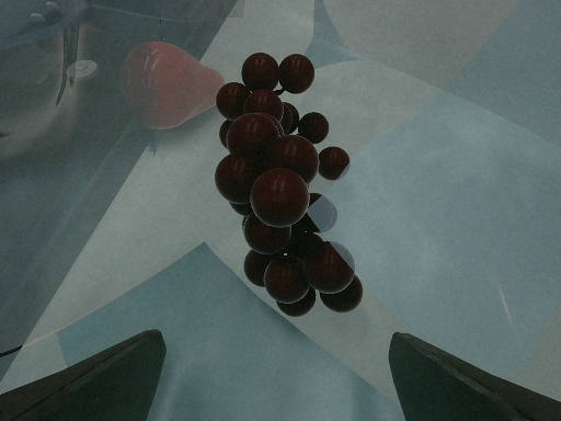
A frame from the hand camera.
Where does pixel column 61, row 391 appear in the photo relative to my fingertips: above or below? Pixel column 61, row 391 appears below the fingertips in the photo.
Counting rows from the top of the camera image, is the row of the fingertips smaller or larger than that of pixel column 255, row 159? The row number is larger for the fingertips.
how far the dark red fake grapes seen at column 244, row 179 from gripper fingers Estimated at 5.3 centimeters.
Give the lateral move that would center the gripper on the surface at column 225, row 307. That's 2.6 centimeters left.
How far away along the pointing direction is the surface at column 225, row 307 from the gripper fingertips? That'd be 3.6 centimeters.
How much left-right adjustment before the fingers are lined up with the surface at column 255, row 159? 0.8 centimeters left, roughly.
